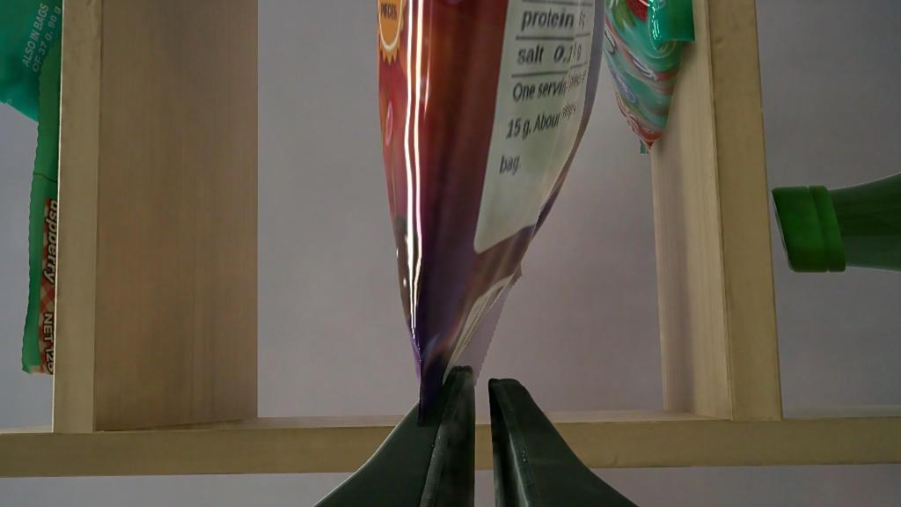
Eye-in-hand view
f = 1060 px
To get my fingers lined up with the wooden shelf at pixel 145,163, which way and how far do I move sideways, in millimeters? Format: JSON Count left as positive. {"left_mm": 115}
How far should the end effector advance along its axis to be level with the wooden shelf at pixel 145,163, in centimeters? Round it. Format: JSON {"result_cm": 20}
